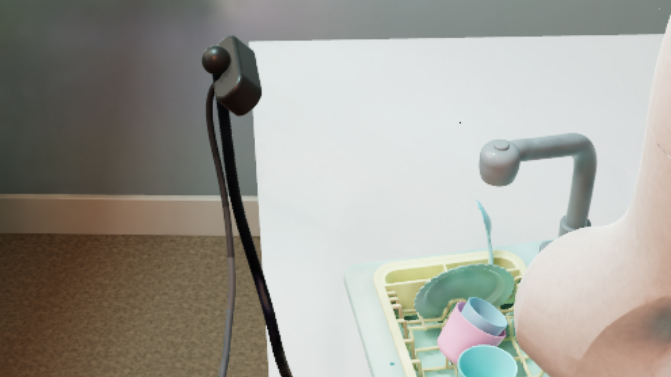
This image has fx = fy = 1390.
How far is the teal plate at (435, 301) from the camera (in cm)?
123.7
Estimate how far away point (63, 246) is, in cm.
264.4
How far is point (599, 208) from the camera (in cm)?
149.9
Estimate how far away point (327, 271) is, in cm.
144.5
